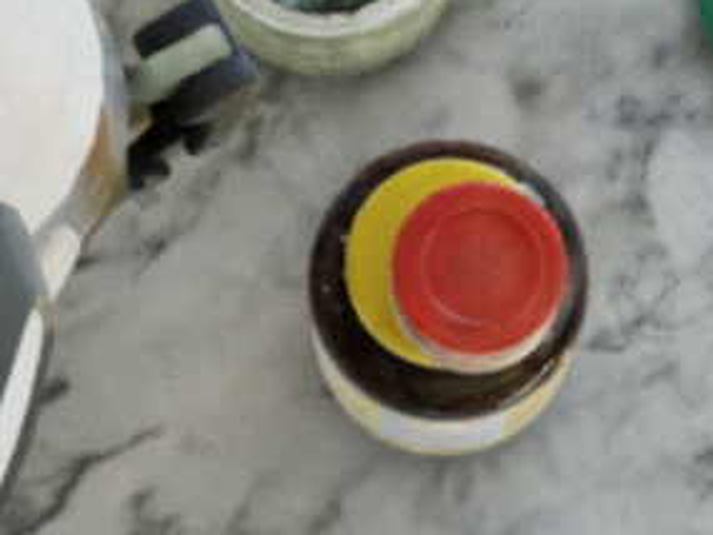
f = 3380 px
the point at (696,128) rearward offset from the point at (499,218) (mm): 219
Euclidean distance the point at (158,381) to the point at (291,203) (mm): 70
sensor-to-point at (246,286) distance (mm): 1069
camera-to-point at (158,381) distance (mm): 1065
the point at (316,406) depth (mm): 1063
